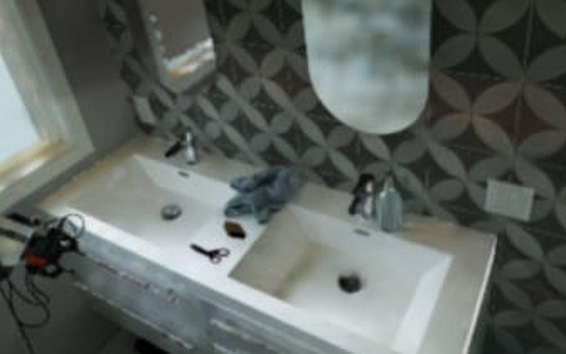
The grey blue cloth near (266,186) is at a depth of 157cm.
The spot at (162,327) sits 180cm from the camera.
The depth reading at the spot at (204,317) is 156cm.
